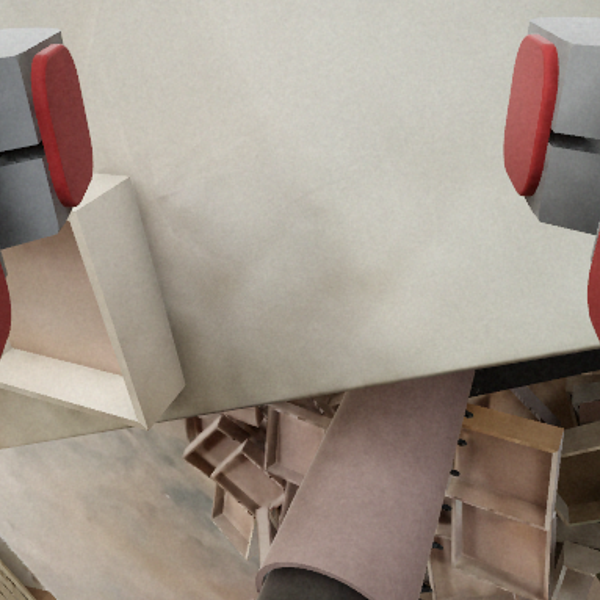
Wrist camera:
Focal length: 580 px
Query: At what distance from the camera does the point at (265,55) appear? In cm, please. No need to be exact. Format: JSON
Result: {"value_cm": 32}
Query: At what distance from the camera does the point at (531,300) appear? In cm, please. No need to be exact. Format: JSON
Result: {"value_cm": 34}
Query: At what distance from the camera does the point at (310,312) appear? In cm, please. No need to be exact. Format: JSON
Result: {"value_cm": 42}
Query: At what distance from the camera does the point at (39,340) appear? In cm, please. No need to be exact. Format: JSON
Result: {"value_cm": 55}
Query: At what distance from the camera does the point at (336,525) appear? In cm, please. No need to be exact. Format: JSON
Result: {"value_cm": 57}
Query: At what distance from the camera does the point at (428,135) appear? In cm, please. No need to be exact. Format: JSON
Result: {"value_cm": 31}
